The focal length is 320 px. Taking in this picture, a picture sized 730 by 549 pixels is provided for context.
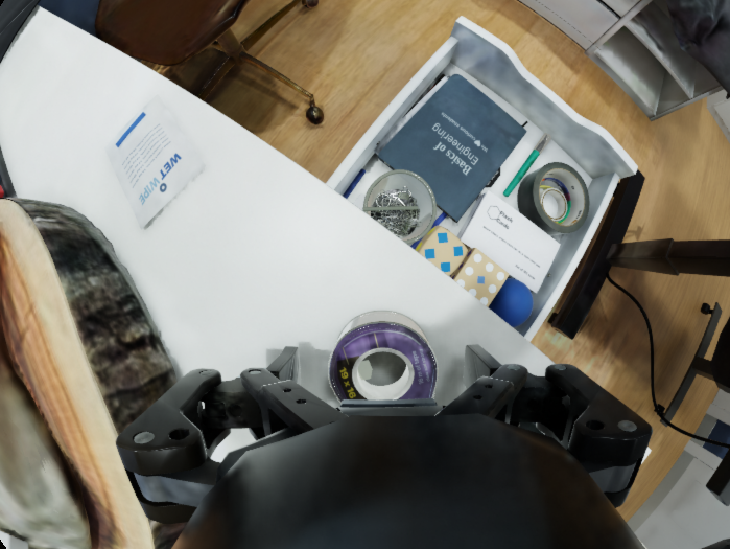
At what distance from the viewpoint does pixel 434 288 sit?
166mm

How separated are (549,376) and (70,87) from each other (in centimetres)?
41.1

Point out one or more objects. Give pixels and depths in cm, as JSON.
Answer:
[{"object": "brown office chair", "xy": [143, 7], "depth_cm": 41.9}, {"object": "small white packet", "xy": [158, 153], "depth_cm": 16.2}, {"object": "blue notebook", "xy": [439, 144], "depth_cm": 37.6}, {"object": "tape roll", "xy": [396, 338], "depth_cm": 14.3}]

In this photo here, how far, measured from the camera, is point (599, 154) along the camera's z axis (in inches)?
13.41

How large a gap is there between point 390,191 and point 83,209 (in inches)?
13.30

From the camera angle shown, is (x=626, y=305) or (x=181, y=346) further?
(x=626, y=305)

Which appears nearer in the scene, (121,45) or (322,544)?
(322,544)

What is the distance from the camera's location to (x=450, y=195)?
382 millimetres

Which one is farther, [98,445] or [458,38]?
[458,38]

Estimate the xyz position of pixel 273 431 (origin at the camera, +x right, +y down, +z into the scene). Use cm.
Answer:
(-2.9, 4.9, 8.8)

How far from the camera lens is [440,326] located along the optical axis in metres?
0.167

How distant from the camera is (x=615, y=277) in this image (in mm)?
897

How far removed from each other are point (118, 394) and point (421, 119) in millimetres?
419

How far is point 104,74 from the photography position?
16.4 cm

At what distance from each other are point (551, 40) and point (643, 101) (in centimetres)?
47.6

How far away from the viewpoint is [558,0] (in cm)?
69.8

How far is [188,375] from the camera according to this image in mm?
100

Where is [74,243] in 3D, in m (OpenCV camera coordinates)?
(-0.176, -0.019, 0.133)
